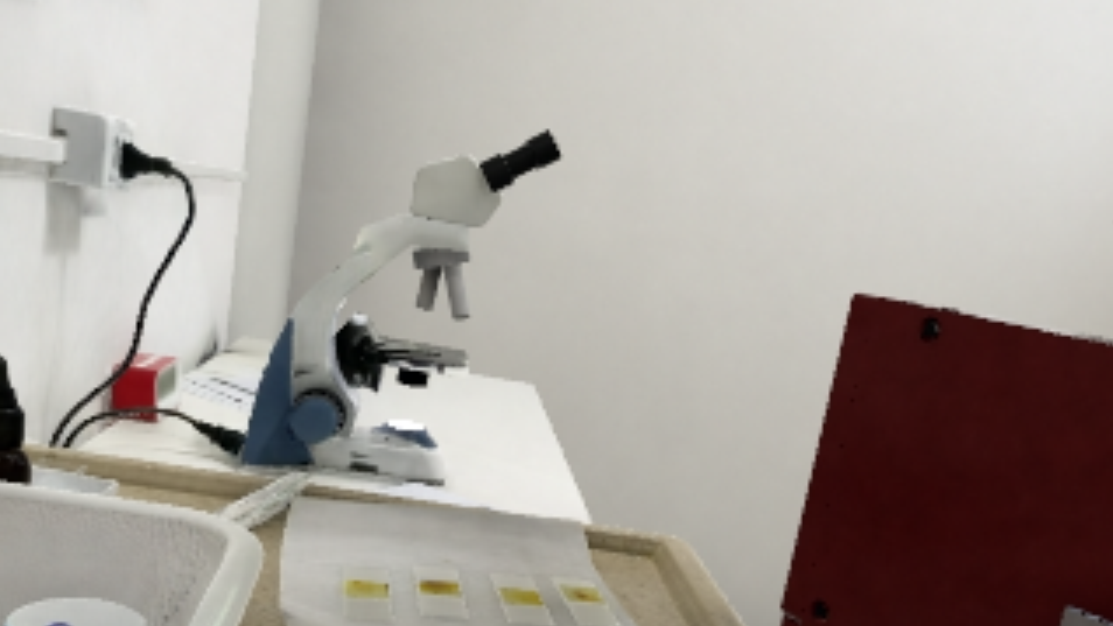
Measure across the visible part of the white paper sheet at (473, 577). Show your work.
Actual size ≈ 19.4 cm
Edges: (280, 562), (608, 589)
Apparent size = √((608 − 280)² + (589 − 562)²) = 329 px
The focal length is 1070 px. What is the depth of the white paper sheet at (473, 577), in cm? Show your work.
Distance from the camera = focal length × actual size ÷ apparent size = 1070 × 19.4 ÷ 329 = 63.1 cm
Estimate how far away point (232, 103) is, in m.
1.61
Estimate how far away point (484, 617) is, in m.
0.57
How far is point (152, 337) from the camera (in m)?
1.33
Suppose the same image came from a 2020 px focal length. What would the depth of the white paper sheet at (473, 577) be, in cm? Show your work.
Distance from the camera = focal length × actual size ÷ apparent size = 2020 × 19.4 ÷ 329 = 119.1 cm
